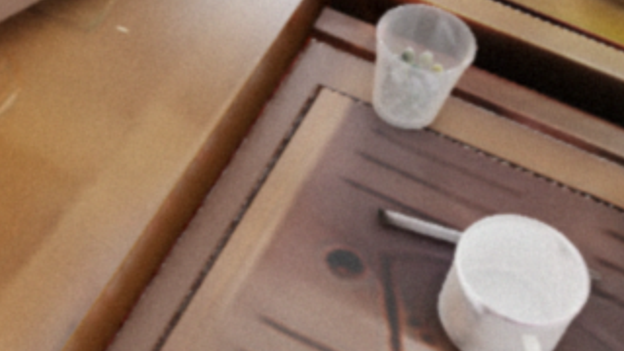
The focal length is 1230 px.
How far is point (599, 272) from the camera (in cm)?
77.4
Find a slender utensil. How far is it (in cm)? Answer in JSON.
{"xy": [410, 225], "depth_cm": 77.2}
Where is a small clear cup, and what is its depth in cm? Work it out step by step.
Pixel: (424, 32)
Edges: (420, 128), (428, 6)
Span in the image = √((428 − 420)² + (128 − 6)²) = 122 px
True span ≈ 8.2 cm
Distance from the camera = focal length × true span / span in the image = 1230 × 8.2 / 122 = 82.7 cm
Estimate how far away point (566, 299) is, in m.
0.722
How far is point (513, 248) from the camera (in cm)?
74.1
